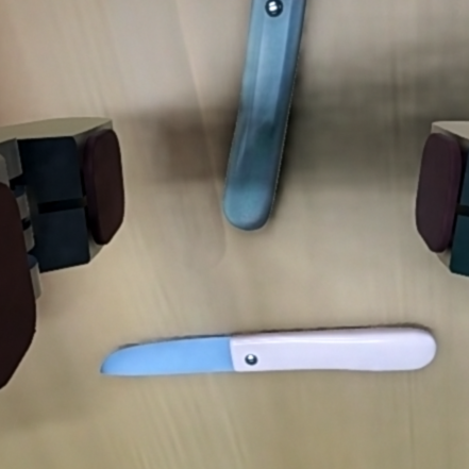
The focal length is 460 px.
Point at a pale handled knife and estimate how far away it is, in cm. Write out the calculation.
Location: (150, 359)
Edge pixels: (109, 354), (435, 348)
Size in pixels = sqrt((435 - 109)^2 + (354 - 348)^2) = 326 px
Actual size: about 16.4 cm
Distance = focal length * actual size / size in pixels = 460 * 16.4 / 326 = 23.1 cm
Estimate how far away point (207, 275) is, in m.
0.226
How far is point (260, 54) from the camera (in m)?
0.178
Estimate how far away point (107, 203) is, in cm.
12.7
